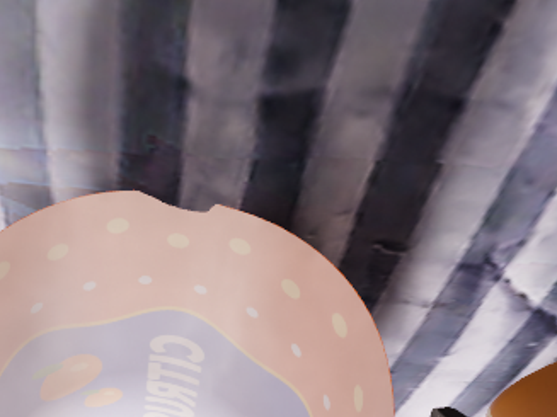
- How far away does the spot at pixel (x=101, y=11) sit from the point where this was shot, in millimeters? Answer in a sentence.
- The distance between the lens and the spot at pixel (x=101, y=11) is 91 mm.
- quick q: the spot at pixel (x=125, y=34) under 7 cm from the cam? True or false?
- False.
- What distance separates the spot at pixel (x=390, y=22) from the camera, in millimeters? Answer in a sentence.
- Looking through the camera, the spot at pixel (x=390, y=22) is about 98 mm away.
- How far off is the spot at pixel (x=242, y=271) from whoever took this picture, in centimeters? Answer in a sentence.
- The camera is separated from the spot at pixel (x=242, y=271) by 12.4 cm.
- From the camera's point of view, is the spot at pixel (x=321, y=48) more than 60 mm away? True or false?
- True.
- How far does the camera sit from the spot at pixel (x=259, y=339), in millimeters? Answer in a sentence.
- In camera coordinates, the spot at pixel (x=259, y=339) has a depth of 131 mm.
